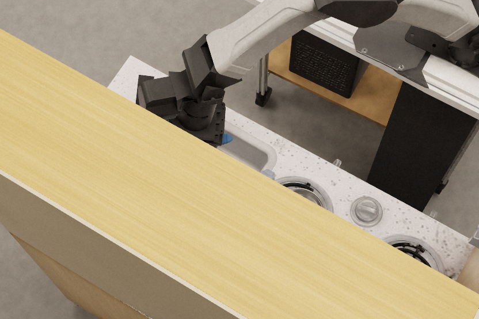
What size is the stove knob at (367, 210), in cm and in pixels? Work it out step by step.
True size: about 3.9 cm
Edge pixels: (367, 199), (367, 222)
Apparent size = 222 - 199 = 23 px
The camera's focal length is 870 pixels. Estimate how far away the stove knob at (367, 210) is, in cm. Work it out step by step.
Distance = focal length * true size / apparent size = 870 * 3.9 / 23 = 147.5 cm
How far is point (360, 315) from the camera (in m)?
0.951
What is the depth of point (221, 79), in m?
1.238
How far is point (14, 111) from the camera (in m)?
1.065
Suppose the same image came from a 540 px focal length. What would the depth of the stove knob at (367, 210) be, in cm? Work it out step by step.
Distance = focal length * true size / apparent size = 540 * 3.9 / 23 = 91.6 cm
